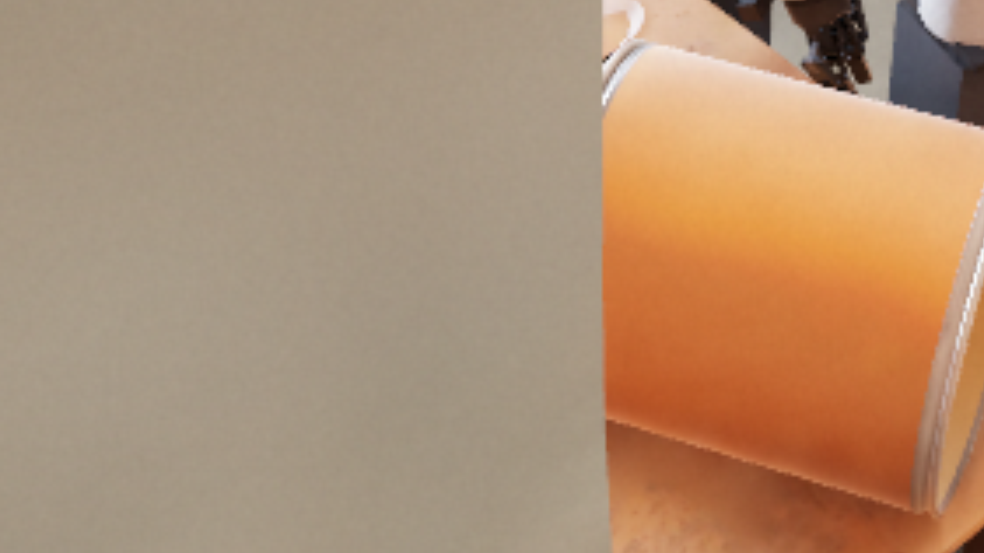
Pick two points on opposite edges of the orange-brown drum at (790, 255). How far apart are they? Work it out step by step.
Real size ≈ 38.6 cm
Endpoints: (738, 457), (833, 91)
Size in pixels = sqrt((833 - 738)^2 + (457 - 91)^2) = 378 px
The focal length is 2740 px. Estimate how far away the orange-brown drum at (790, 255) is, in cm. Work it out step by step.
Depth = focal length * real size / size in pixels = 2740 * 38.6 / 378 = 279.8 cm
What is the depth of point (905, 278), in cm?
266.7
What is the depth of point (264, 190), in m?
1.757
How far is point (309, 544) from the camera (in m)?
2.047
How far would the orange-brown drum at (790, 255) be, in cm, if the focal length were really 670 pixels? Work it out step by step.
Depth = focal length * real size / size in pixels = 670 * 38.6 / 378 = 68.4 cm
